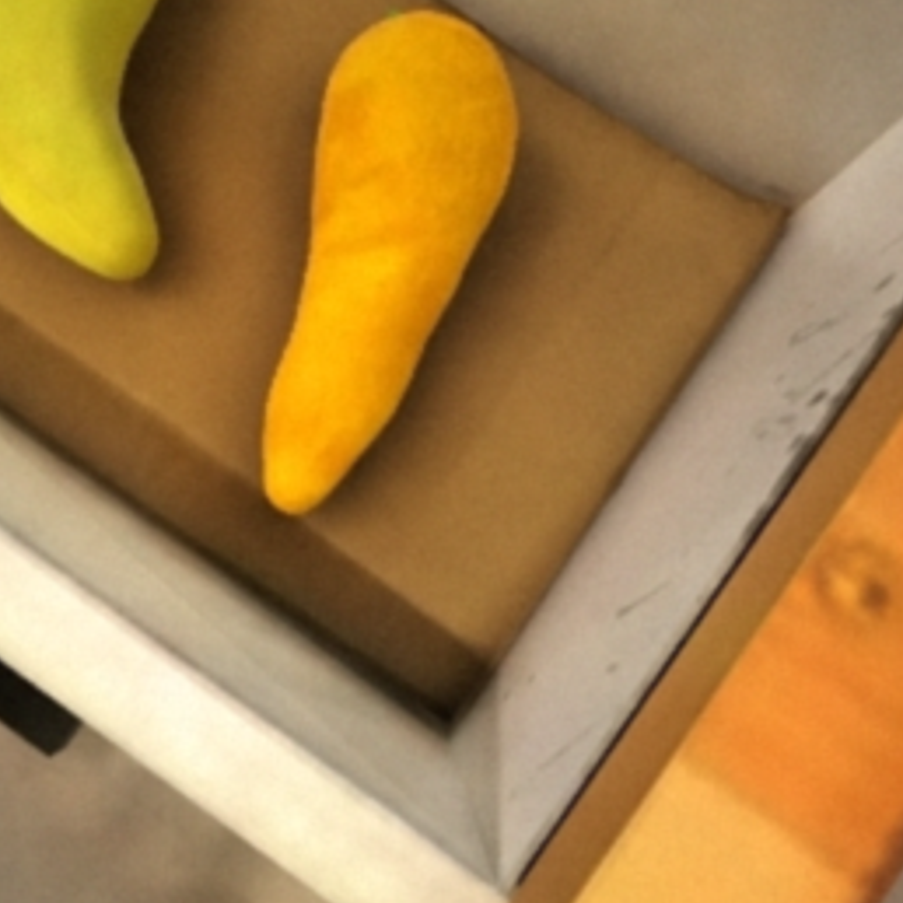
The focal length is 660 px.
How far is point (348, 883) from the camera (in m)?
0.07
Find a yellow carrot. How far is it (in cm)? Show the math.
Position in the image: (358, 316)
Edges: (356, 461), (440, 14)
Span in pixels = √((440 - 356)² + (461 - 14)²) = 455 px
Actual span ≈ 8.9 cm
Depth = focal length · actual span / span in pixels = 660 · 8.9 / 455 = 12.9 cm
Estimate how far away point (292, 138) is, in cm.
15.6
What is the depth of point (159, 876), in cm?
61.7
